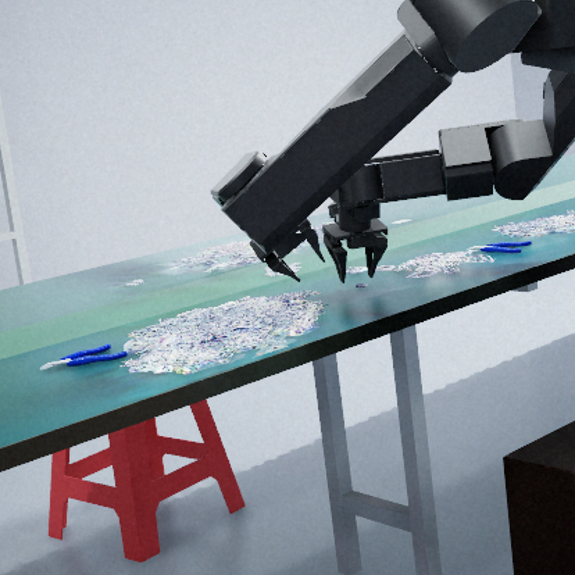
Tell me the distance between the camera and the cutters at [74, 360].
1.68 m.
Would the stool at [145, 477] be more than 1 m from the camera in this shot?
Yes.
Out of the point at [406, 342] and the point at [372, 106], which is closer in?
The point at [372, 106].
